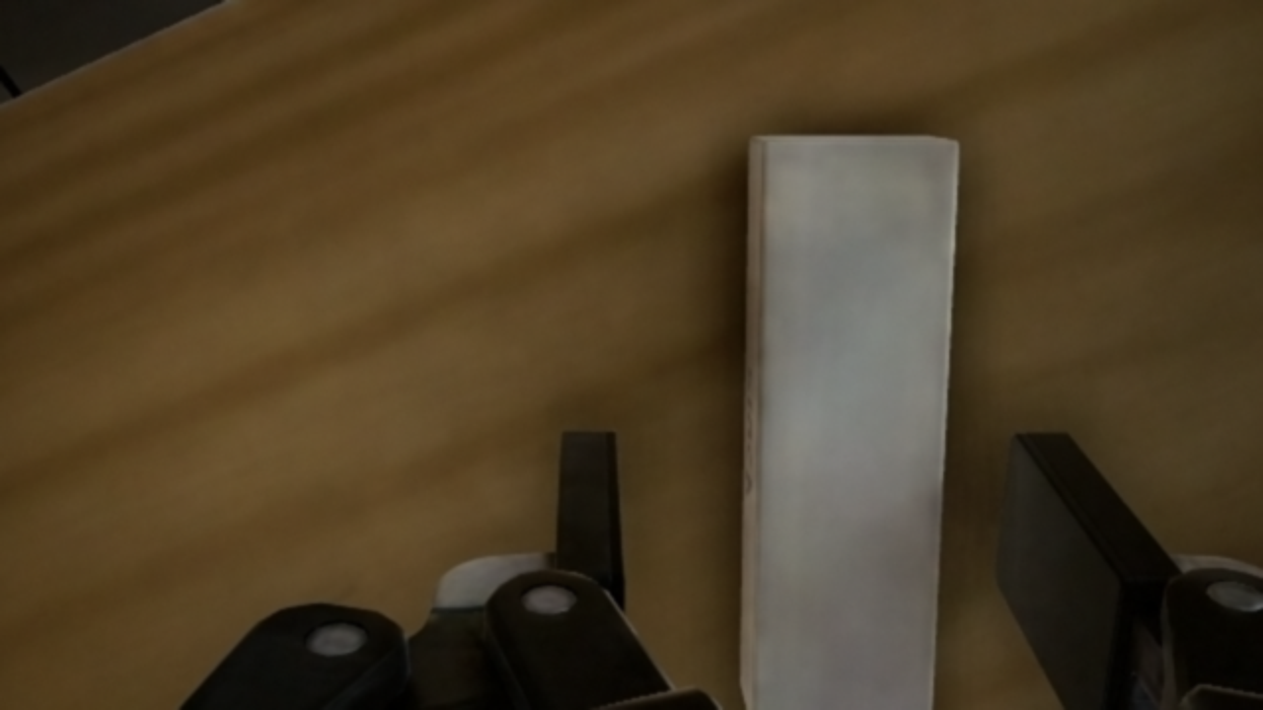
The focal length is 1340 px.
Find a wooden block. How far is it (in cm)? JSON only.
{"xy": [823, 645], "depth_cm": 16.9}
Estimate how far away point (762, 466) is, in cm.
16.4
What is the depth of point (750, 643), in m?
0.171
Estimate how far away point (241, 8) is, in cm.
16.6
